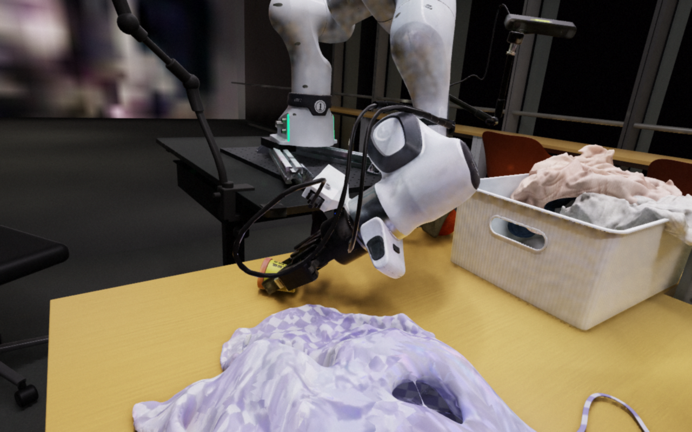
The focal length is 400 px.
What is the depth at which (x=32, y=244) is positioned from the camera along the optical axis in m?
1.324

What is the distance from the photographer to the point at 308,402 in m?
0.345

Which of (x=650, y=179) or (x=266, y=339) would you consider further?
(x=650, y=179)

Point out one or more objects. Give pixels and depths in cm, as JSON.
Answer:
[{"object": "pale pink cloth", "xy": [606, 181], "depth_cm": 69.6}]

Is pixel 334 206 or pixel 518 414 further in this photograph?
pixel 334 206

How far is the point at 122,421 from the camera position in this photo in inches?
15.05

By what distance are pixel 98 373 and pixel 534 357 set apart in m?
0.527

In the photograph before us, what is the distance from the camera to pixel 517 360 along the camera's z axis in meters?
0.510

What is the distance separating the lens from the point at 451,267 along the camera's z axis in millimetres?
768

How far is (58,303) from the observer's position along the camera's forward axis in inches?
22.08

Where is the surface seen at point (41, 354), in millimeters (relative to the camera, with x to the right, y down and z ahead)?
(-1175, 535, 1531)

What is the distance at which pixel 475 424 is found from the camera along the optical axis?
1.185ft

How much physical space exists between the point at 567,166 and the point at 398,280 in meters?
0.381

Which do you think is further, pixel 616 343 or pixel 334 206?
pixel 616 343

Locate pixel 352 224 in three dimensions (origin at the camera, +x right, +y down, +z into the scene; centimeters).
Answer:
(1.0, 1.2, 55.9)

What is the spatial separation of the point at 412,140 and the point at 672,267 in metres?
0.558

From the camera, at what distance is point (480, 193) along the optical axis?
696 millimetres

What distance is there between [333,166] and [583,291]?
29.28 inches
